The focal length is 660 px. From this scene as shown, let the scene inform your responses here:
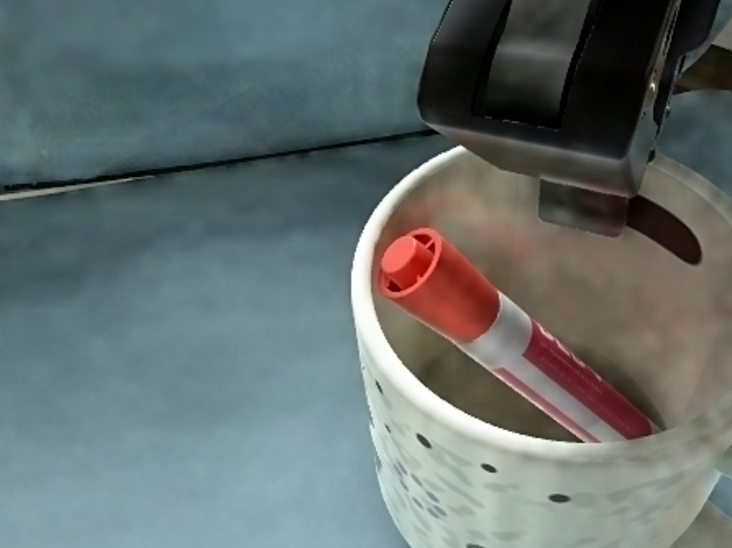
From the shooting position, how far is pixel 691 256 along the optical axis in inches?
6.47

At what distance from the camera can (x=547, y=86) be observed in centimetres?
8.0

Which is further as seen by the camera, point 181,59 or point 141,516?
point 181,59

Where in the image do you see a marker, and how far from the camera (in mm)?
(586, 397), 175 mm

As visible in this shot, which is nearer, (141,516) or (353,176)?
(141,516)

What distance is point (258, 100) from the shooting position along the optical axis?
0.335 meters

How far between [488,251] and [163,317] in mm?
152

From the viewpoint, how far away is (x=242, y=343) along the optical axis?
27.6 centimetres

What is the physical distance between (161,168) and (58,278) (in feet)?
0.293

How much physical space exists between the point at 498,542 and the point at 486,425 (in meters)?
0.046

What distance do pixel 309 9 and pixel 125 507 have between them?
0.754ft

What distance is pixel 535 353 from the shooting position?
0.532ft

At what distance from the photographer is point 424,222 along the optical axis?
177mm

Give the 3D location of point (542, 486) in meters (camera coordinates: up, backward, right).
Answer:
(-0.039, -0.125, 0.033)

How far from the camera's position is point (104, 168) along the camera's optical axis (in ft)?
1.167

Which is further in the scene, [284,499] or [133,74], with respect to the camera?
[133,74]

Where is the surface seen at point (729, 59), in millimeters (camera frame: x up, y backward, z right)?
(363, -1156, 614)

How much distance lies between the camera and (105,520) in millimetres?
235
